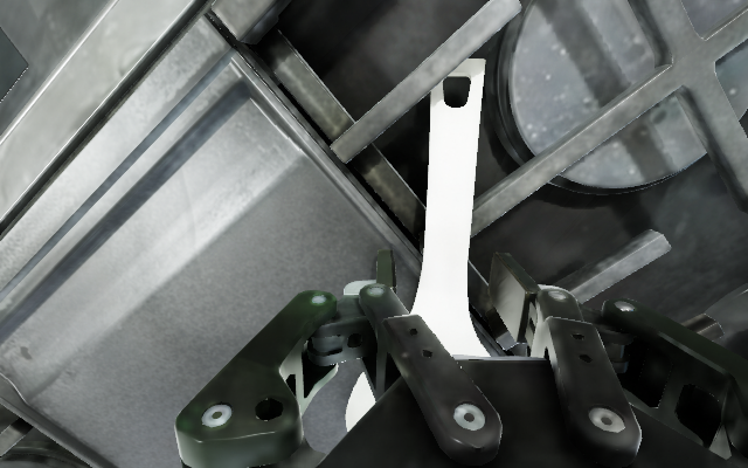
Your fingertips get to the surface at 618,60 if you move the hand 77 millimeters right, 89 millimeters up and 24 millimeters forward.
In the end effector's own frame, reaching the surface at 254,131 takes a move of 81 millimeters left, 60 millimeters up and 10 millimeters forward.
In the left-right direction, the surface at 394,62 is displaced from the claw by 20 millimeters left.
